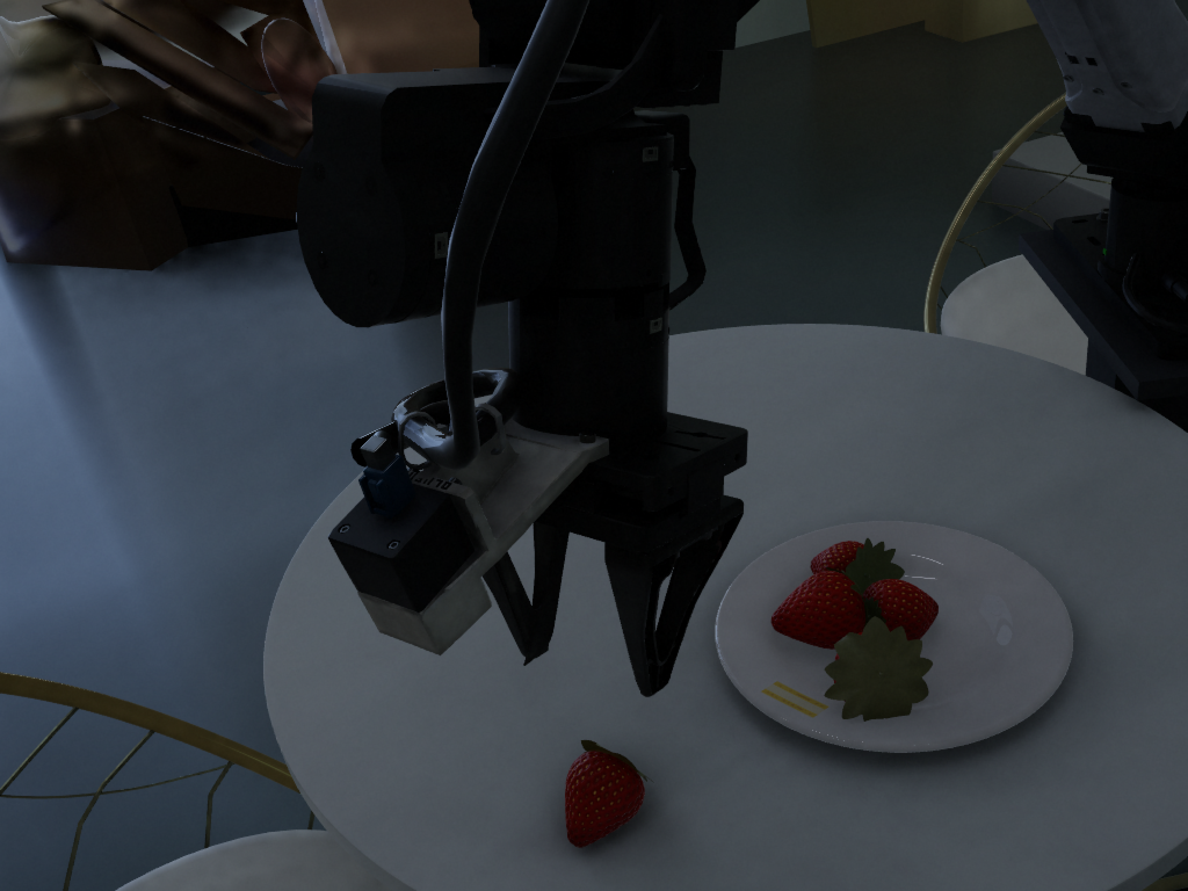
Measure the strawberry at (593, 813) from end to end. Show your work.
True size ≈ 3.9 cm
Opposite edges: (579, 847), (619, 754)
Size in the image = √((619 − 579)² + (847 − 754)²) = 101 px
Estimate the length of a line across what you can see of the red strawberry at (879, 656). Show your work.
True size ≈ 4.1 cm
Opposite edges: (873, 719), (883, 622)
Size in the image = √((883 − 873)² + (719 − 622)²) = 98 px
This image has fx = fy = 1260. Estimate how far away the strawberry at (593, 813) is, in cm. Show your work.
Depth = focal length × true size / size in the image = 1260 × 3.9 / 101 = 48.7 cm
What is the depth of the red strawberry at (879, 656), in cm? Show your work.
Depth = focal length × true size / size in the image = 1260 × 4.1 / 98 = 52.7 cm
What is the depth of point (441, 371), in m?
2.38
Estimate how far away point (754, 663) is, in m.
0.56
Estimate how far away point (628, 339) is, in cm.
42.4
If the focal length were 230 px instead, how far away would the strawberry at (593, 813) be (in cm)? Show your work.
Depth = focal length × true size / size in the image = 230 × 3.9 / 101 = 8.9 cm
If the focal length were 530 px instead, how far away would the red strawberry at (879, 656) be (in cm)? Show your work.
Depth = focal length × true size / size in the image = 530 × 4.1 / 98 = 22.2 cm
